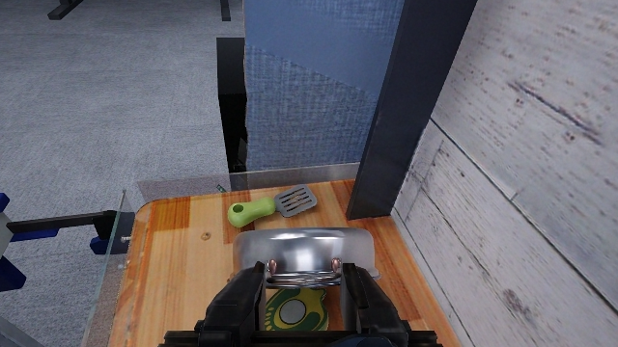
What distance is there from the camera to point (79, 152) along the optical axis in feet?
3.752

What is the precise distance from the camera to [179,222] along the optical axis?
0.963ft

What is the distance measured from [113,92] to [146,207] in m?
1.499

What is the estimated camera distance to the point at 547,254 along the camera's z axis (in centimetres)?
15.6

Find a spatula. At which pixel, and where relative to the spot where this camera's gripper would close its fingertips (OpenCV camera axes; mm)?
(238, 218), offset (-64, -13, 132)

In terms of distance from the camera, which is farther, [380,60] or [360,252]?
[380,60]

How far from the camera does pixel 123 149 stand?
1.174 metres

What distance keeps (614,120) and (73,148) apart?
4.785ft

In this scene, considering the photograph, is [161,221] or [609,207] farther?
[161,221]

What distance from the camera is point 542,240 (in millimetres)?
158

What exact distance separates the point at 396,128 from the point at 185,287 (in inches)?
8.36

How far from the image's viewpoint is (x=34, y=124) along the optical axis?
125.0 centimetres

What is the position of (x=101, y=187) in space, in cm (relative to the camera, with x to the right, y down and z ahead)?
(-70.1, 4.7, 102.3)

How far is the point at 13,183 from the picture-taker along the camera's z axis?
1006 mm

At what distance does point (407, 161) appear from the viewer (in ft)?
0.883

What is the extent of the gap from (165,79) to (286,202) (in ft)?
5.261

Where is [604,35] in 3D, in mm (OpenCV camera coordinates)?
(120, -56, 123)

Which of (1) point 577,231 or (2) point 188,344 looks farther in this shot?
(1) point 577,231
